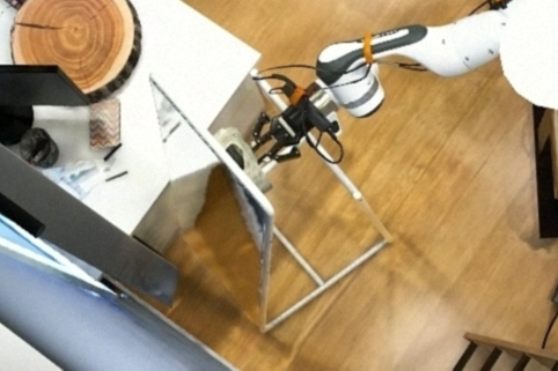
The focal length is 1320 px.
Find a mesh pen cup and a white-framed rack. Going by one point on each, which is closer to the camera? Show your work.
Mesh pen cup: at (45, 163), depth ≈ 350.7 cm
White-framed rack: at (228, 227), depth ≈ 316.0 cm
Compare the depths: 316.0 < 350.7
Closer: white-framed rack
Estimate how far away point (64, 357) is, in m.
1.481
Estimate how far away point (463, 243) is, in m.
4.096
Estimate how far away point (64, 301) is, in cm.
222.3
